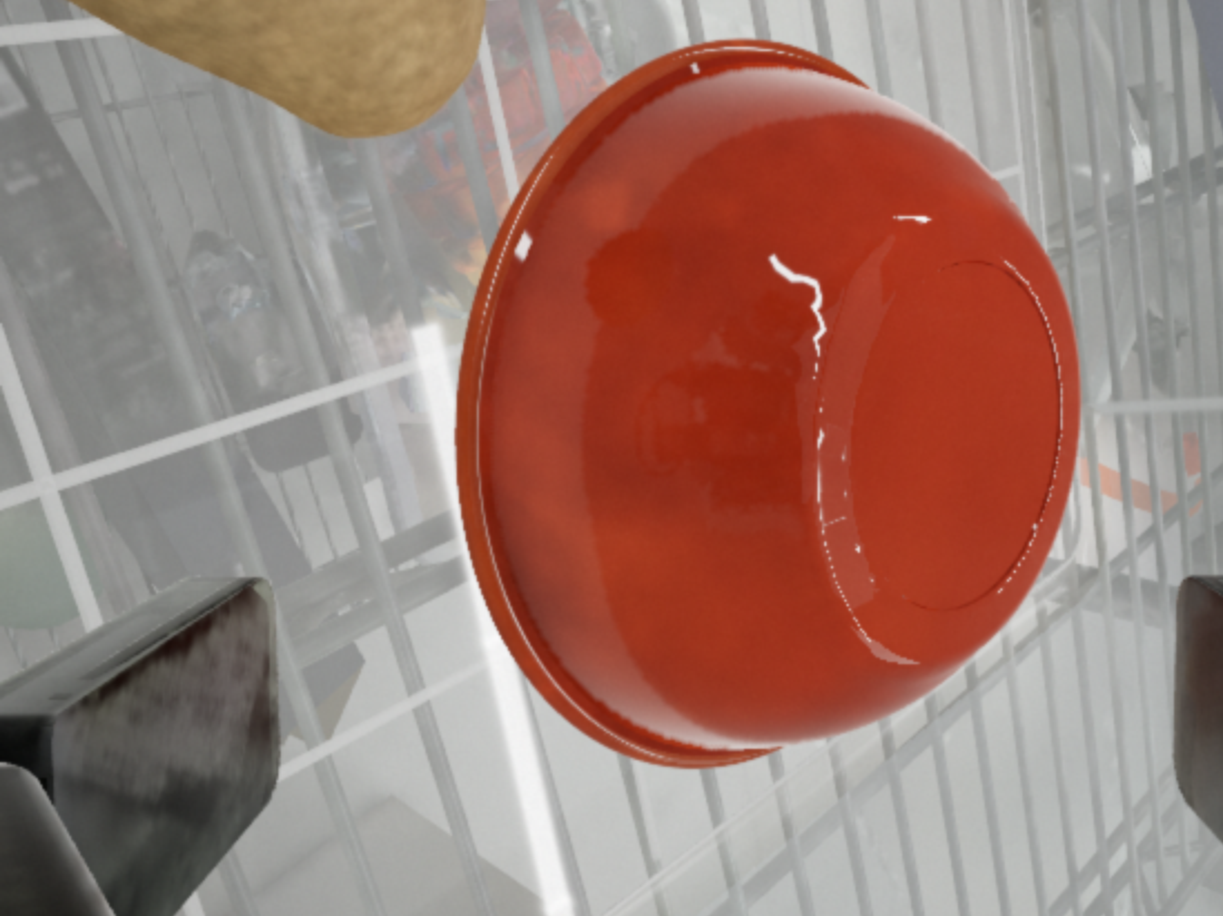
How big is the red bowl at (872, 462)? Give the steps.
Actual size ≈ 13.6 cm
Opposite edges: (661, 55), (854, 730)
Apparent size = √((854 − 661)² + (730 − 55)²) = 702 px
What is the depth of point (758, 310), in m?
0.19
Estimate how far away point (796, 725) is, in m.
0.22
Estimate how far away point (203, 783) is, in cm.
9.2
